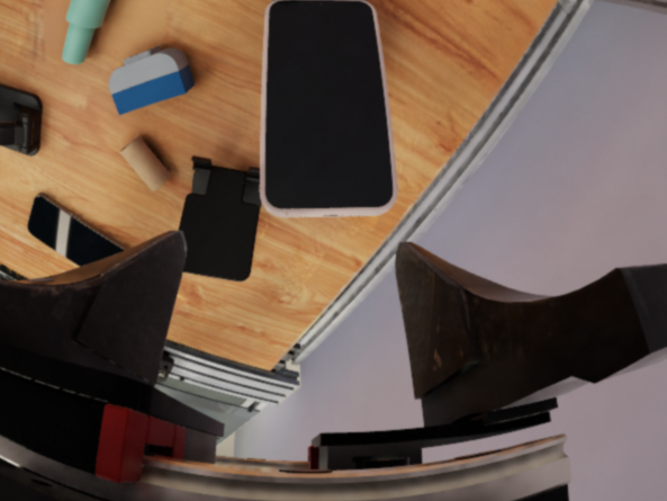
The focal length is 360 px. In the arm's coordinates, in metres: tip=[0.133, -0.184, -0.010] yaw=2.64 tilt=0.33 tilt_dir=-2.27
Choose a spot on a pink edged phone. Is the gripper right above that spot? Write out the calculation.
Pink edged phone: pixel (326, 104)
Where the gripper would land: (285, 172)
Gap right in the picture: about 0.023 m
Gap up in the picture: about 0.031 m
Picture right, in the arm's axes = (cos(yaw), sin(yaw)) = (cos(2.64), sin(2.64)) = (-0.877, 0.481)
Picture up, in the arm's axes = (-sin(yaw), cos(yaw)) = (-0.481, -0.877)
Move = gap right * picture right + gap up * picture up = 0.023 * (-0.877, 0.481) + 0.031 * (-0.481, -0.877) = (-0.035, -0.016) m
Target = tip + move = (0.133, -0.184) + (-0.035, -0.016) = (0.098, -0.200) m
Length of the move = sqrt((-0.035)^2 + (-0.016)^2) = 0.038 m
Lined up (within 0.02 m)? 0.038 >= 0.02, so no
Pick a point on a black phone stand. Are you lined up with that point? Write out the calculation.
Black phone stand: pixel (216, 230)
Where the gripper would land: (285, 172)
Gap right in the picture: about -0.055 m
Gap up in the picture: about -0.085 m
Picture right, in the arm's axes = (cos(yaw), sin(yaw)) = (cos(2.64), sin(2.64)) = (-0.877, 0.481)
Picture up, in the arm's axes = (-sin(yaw), cos(yaw)) = (-0.481, -0.877)
Move = gap right * picture right + gap up * picture up = -0.055 * (-0.877, 0.481) + (-0.085) * (-0.481, -0.877) = (0.089, 0.048) m
Target = tip + move = (0.133, -0.184) + (0.089, 0.048) = (0.222, -0.136) m
Length of the move = sqrt(0.089^2 + 0.048^2) = 0.101 m
Lined up (within 0.02 m)? 0.101 >= 0.02, so no
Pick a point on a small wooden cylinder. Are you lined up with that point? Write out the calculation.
Small wooden cylinder: pixel (136, 159)
Where the gripper would land: (285, 172)
Gap right in the picture: about -0.134 m
Gap up in the picture: about -0.042 m (measured in the arm's xy plane; from this camera angle, the point appears above the landing spot)
Picture right, in the arm's axes = (cos(yaw), sin(yaw)) = (cos(2.64), sin(2.64)) = (-0.877, 0.481)
Picture up, in the arm's axes = (-sin(yaw), cos(yaw)) = (-0.481, -0.877)
Move = gap right * picture right + gap up * picture up = -0.134 * (-0.877, 0.481) + (-0.042) * (-0.481, -0.877) = (0.138, -0.028) m
Target = tip + move = (0.133, -0.184) + (0.138, -0.028) = (0.271, -0.212) m
Length of the move = sqrt(0.138^2 + (-0.028)^2) = 0.141 m
Lined up (within 0.02 m)? 0.141 >= 0.02, so no
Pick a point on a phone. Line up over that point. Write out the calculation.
Phone: pixel (43, 215)
Where the gripper would land: (285, 172)
Gap right in the picture: about -0.284 m
Gap up in the picture: about -0.115 m
Picture right, in the arm's axes = (cos(yaw), sin(yaw)) = (cos(2.64), sin(2.64)) = (-0.877, 0.481)
Picture up, in the arm's axes = (-sin(yaw), cos(yaw)) = (-0.481, -0.877)
Move = gap right * picture right + gap up * picture up = -0.284 * (-0.877, 0.481) + (-0.115) * (-0.481, -0.877) = (0.304, -0.036) m
Target = tip + move = (0.133, -0.184) + (0.304, -0.036) = (0.437, -0.220) m
Length of the move = sqrt(0.304^2 + (-0.036)^2) = 0.306 m
Already lined up (within 0.02 m)? 0.306 >= 0.02, so no
